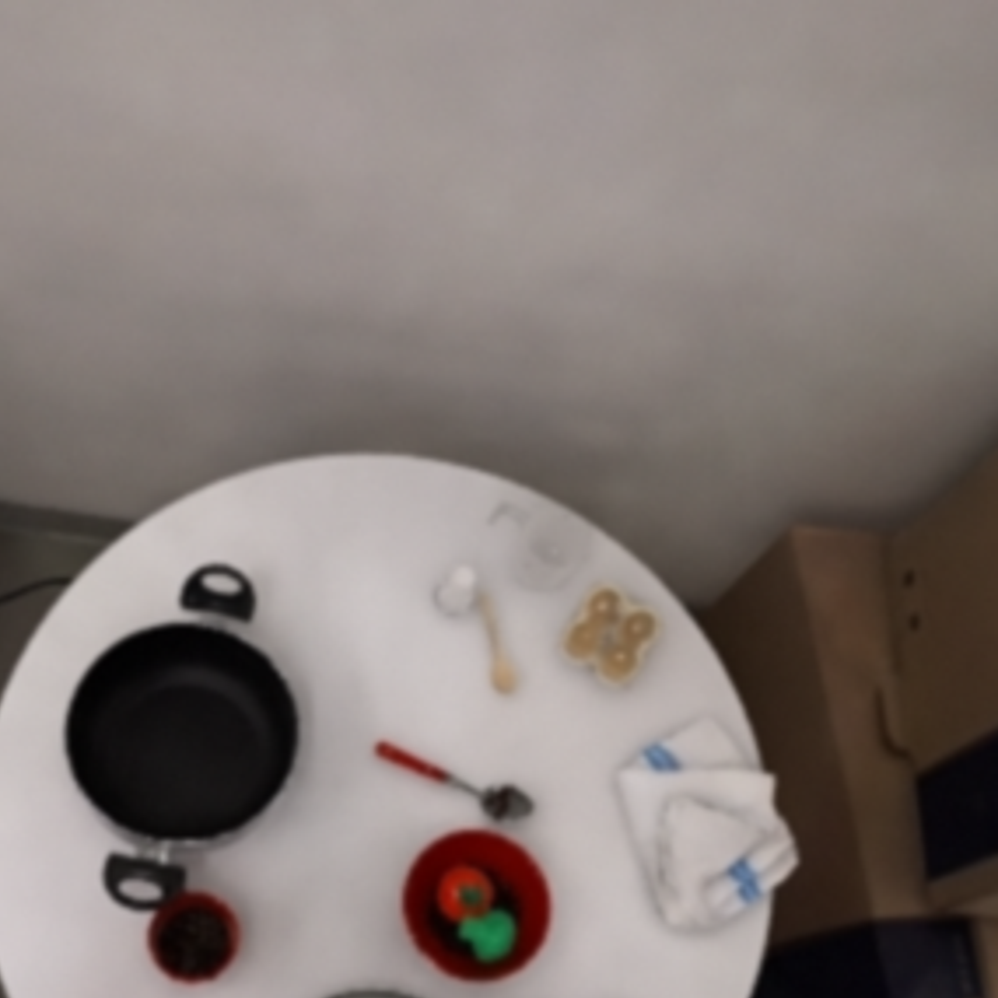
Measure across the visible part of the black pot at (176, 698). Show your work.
Physical size ≈ 25.4 cm
Opposite edges: (101, 651), (258, 825)
Size in pixels = √((258 - 101)² + (825 - 651)²) = 234 px
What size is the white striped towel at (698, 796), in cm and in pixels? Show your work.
Physical size ≈ 21.6 cm
Opposite edges: (677, 732), (736, 909)
Size in pixels = √((736 - 677)² + (909 - 732)²) = 187 px
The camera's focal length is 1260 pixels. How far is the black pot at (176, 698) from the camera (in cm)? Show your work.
Depth = focal length × physical size / size in pixels = 1260 × 25.4 / 234 = 136.8 cm
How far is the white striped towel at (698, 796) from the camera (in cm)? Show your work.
Depth = focal length × physical size / size in pixels = 1260 × 21.6 / 187 = 145.5 cm
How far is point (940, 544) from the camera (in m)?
1.733
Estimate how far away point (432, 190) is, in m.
1.388
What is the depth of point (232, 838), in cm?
131.9
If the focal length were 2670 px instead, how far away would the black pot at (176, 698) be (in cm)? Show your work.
Depth = focal length × physical size / size in pixels = 2670 × 25.4 / 234 = 289.8 cm
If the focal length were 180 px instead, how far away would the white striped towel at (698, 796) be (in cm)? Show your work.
Depth = focal length × physical size / size in pixels = 180 × 21.6 / 187 = 20.8 cm
